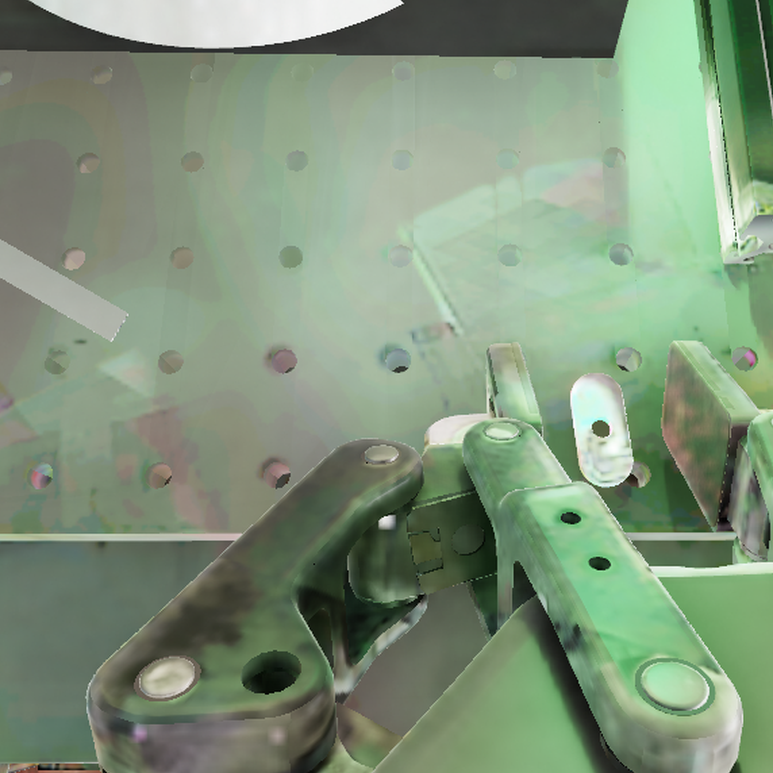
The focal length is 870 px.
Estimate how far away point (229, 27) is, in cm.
17.3
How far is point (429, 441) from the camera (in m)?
0.141
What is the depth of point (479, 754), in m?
0.079
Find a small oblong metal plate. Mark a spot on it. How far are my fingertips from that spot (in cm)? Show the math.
Where the fingertips would meet: pixel (591, 383), depth ≈ 17.8 cm
Small oblong metal plate: pixel (595, 391), depth ≈ 18.6 cm
Forward = object depth - fingertip depth = 18.6 - 17.8 = 0.8 cm
Right of the fingertips ≈ 0.2 cm
Down from the fingertips ≈ 0.2 cm
Straight-line distance = √(forward² + right² + down²) = √(0.8² + 0.2² + 0.2²) = 0.8 cm
